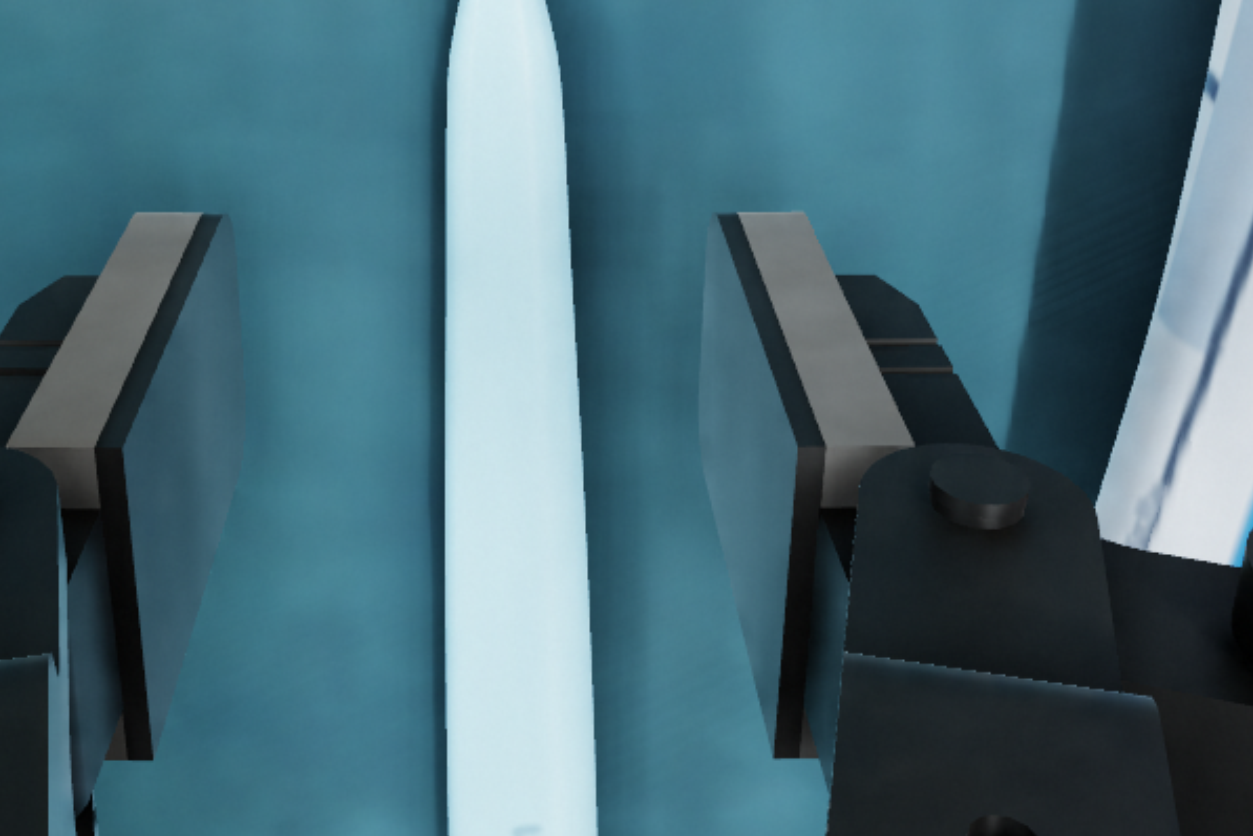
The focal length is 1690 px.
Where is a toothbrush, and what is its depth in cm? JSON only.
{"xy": [536, 591], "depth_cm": 16.2}
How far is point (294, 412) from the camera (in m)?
0.163
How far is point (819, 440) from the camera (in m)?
0.095
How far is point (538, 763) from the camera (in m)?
0.171
